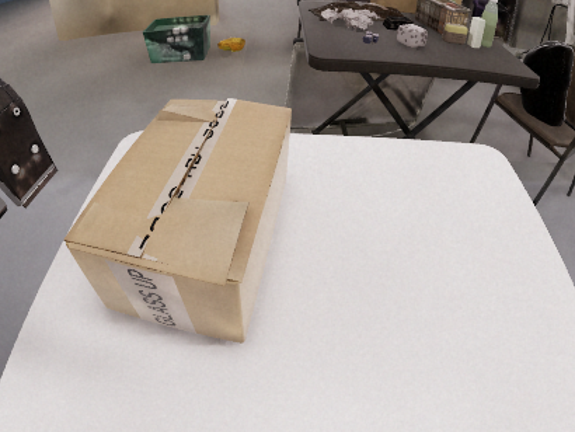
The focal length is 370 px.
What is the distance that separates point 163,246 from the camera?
239mm

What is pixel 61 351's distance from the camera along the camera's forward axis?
0.276m

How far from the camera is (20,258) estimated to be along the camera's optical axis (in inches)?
49.74

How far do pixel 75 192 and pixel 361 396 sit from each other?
1.699 metres

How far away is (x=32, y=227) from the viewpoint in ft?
4.548

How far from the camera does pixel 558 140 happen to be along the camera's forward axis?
47.27 inches

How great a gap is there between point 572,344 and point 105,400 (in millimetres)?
447

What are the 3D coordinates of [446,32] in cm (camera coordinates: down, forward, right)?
(-57.8, 101.0, 53.4)

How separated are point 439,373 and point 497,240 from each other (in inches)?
7.39

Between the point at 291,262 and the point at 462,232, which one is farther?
the point at 462,232

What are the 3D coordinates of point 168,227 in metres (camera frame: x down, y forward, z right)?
(0.009, 0.249, -0.083)

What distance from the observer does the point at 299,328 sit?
12.41 inches

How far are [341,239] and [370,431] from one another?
200mm

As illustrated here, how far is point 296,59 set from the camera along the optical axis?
1553mm

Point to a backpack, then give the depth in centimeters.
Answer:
(553, 103), 122.3 centimeters

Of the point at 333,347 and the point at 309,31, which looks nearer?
the point at 333,347

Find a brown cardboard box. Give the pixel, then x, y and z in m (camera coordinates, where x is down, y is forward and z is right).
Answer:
(218, 223), at (0.006, 0.252, -0.048)

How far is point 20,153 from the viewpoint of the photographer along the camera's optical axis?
124 mm
